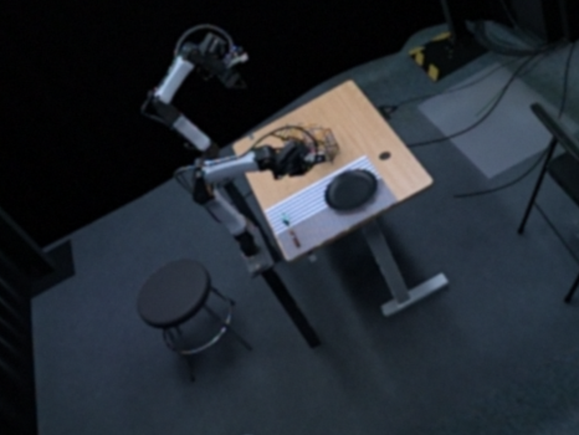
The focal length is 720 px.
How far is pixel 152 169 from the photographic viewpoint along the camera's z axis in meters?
4.215

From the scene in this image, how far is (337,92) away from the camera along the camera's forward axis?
3.156 m

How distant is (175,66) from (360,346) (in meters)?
1.364

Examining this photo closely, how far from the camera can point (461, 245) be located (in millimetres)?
3177

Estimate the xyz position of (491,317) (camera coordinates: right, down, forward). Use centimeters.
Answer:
(80.6, 39.9, 289.0)

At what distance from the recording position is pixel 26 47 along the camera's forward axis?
3563 mm

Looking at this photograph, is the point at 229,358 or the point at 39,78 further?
the point at 39,78

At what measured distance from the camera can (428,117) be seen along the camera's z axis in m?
3.800

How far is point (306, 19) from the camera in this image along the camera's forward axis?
404.0 centimetres

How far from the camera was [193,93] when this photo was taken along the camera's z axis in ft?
13.259

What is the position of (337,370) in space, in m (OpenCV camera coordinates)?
(0.198, 0.636, 3.000)

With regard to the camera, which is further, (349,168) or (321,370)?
(321,370)

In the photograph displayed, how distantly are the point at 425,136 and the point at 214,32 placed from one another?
125.7 cm

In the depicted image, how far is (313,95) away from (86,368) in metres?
2.013

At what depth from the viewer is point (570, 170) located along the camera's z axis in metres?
2.708

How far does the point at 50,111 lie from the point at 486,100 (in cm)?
226.5

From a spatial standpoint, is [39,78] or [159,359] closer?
[159,359]
